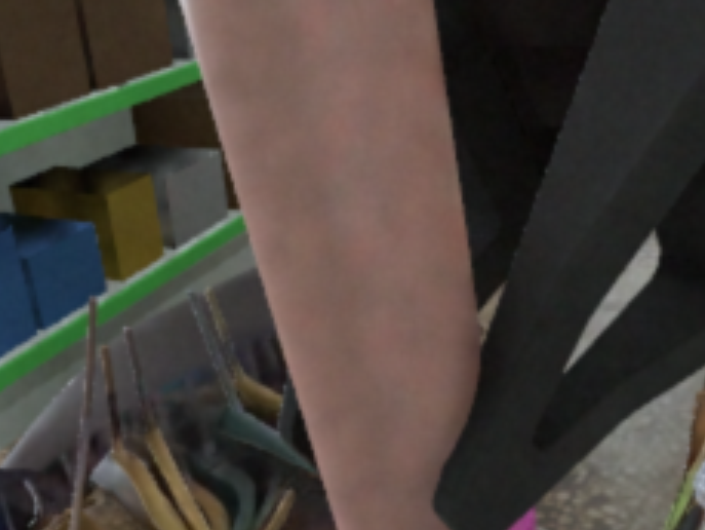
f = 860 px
Input: I want to know how far pixel [355, 358] is from the camera.
Output: Around 101 mm.
Input: Which sits in front relative to the camera, pixel [337, 414] or pixel [146, 50]?
Output: Pixel [337, 414].
Input: how far away is pixel [75, 328] from the camera in this shot
Output: Around 1661 mm.
Input: From where the camera is, is pixel [484, 214] the more distant one compared to pixel [586, 503]? Yes or no?
Output: No.
Input: What is the true 3D distance from pixel [146, 50] to pixel [580, 20]?
Output: Around 1793 mm.
Input: distance camera pixel [580, 20]
Output: Around 135 mm.
